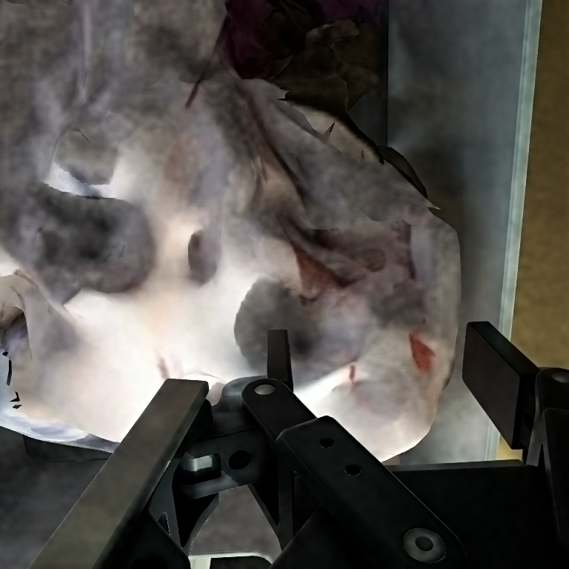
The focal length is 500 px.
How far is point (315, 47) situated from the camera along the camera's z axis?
19.3 cm

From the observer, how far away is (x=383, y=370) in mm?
186

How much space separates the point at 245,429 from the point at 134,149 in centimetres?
10.7

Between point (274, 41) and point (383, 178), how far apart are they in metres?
0.10

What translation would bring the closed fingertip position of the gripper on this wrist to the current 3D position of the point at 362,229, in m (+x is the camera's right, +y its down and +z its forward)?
(-0.002, -0.042, 0.016)

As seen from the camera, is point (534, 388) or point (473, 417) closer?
point (534, 388)

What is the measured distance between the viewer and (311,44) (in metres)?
0.23

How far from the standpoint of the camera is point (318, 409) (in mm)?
199

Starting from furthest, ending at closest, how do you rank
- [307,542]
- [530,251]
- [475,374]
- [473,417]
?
[530,251]
[473,417]
[475,374]
[307,542]

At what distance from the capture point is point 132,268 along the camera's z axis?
180mm

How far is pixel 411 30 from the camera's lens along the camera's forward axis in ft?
0.84

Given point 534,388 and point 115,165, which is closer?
point 534,388

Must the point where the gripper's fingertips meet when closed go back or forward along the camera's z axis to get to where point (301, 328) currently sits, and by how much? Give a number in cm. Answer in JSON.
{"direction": "forward", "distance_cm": 3.9}

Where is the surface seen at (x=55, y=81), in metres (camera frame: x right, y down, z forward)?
(-0.082, -0.073, 0.181)

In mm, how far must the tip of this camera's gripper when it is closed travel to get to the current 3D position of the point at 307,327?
43

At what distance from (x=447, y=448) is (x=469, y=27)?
0.19 metres

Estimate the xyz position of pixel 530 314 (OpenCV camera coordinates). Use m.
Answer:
(0.176, 0.022, 0.360)

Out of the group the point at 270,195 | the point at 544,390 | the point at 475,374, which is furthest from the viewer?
the point at 270,195

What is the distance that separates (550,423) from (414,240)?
0.10 m

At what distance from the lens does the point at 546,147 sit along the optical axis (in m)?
0.33

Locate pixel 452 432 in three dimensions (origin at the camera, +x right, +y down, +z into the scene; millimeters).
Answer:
(80, 71, 240)

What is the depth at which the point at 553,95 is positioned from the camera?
12.48 inches

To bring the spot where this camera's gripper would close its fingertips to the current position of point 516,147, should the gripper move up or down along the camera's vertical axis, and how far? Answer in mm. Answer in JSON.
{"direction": "up", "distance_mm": 68}

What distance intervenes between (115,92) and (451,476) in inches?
6.05

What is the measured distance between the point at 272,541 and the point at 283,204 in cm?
22.0

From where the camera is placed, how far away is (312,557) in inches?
3.03

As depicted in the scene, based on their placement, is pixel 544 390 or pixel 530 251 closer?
pixel 544 390
